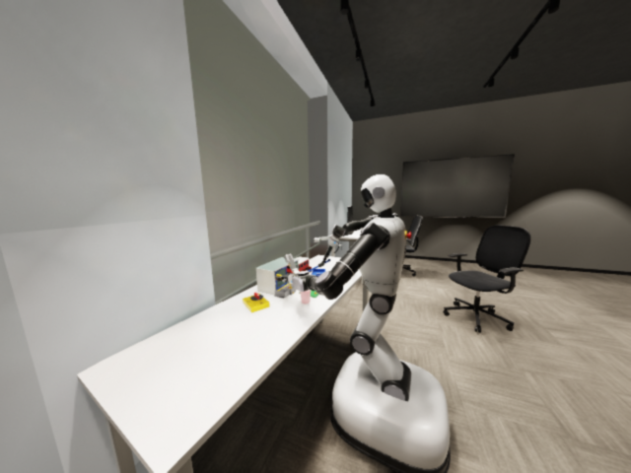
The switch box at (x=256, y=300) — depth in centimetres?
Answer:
About 121.0 cm.
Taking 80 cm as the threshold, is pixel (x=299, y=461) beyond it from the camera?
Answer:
Yes.
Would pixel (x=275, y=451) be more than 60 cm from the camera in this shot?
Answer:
Yes.
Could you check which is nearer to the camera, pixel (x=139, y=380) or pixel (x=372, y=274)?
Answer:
Pixel (x=139, y=380) is closer.
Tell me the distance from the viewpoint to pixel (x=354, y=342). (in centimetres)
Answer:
121.5 cm.
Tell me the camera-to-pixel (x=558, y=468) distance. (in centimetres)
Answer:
Estimated at 106.5 cm.
